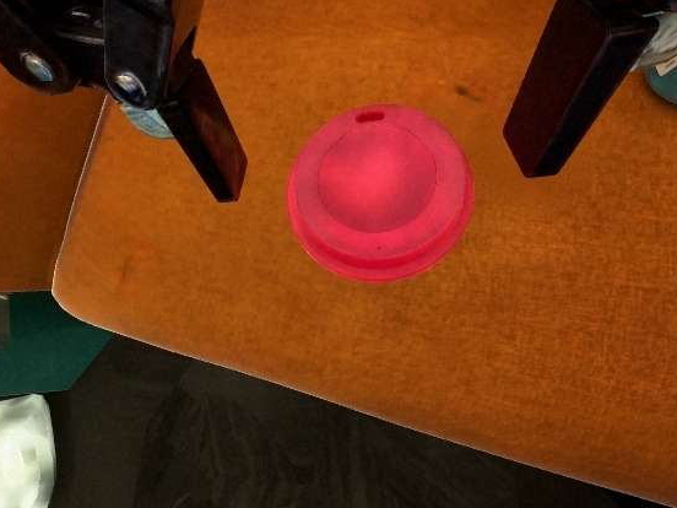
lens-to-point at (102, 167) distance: 33.8 cm.
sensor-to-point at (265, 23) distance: 34.8 cm.
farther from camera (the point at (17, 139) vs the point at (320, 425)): The point at (320, 425).
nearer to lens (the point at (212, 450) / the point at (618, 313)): The point at (618, 313).
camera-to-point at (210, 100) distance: 7.4 cm.
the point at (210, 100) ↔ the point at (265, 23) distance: 38.8 cm.
